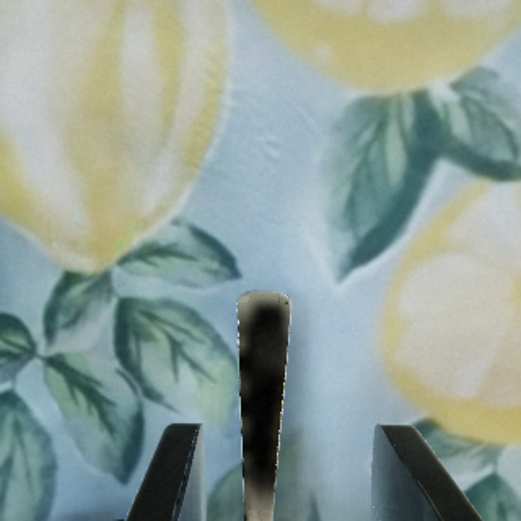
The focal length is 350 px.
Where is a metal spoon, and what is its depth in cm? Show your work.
Pixel: (259, 352)
Opposite edges: (239, 405), (282, 405)
Size in the image = 282 - 239 = 43 px
Real size ≈ 1.0 cm
Depth = focal length × real size / size in the image = 350 × 1.0 / 43 = 8.1 cm
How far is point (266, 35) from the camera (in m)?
0.081
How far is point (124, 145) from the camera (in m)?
0.083
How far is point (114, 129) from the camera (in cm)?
8.2
